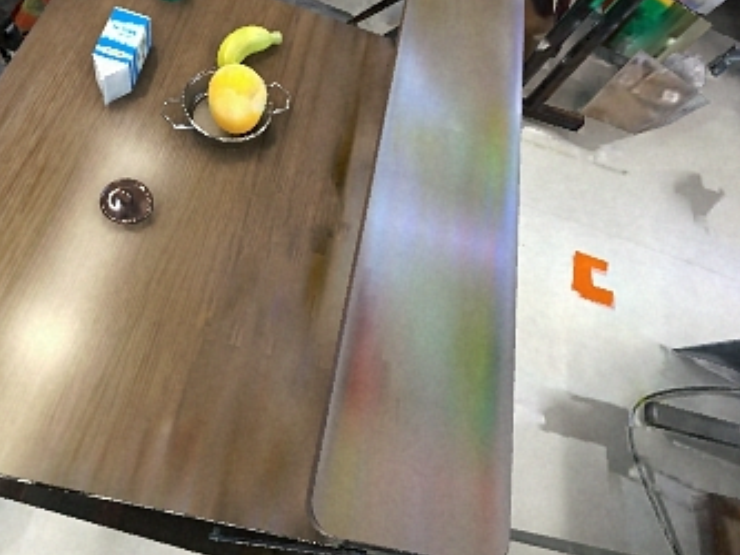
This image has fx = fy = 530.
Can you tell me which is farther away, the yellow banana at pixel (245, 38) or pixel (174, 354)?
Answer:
The yellow banana at pixel (245, 38) is the farther one.
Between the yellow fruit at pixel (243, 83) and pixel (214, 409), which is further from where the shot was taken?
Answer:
The yellow fruit at pixel (243, 83) is the farther one.
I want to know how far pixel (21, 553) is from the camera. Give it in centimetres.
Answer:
The camera is 90.3 cm from pixel (21, 553).
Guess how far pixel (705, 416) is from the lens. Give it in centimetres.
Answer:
Looks like 147.9 cm.
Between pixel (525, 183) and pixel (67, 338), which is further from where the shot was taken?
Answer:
That's pixel (525, 183).
